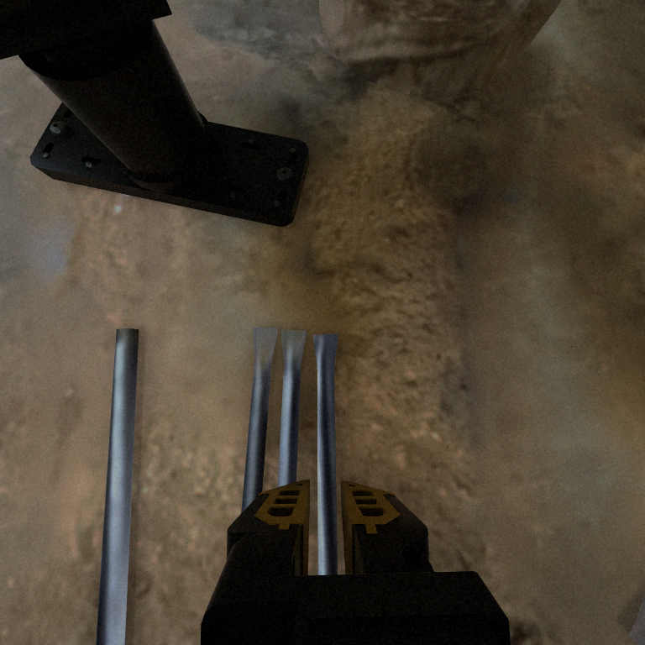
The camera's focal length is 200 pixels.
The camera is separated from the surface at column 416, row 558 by 64 mm.
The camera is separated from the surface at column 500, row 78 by 193 mm.
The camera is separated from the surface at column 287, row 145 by 156 mm.
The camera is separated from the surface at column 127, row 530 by 118 mm.
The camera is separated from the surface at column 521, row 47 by 171 mm.
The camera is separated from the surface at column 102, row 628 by 106 mm.
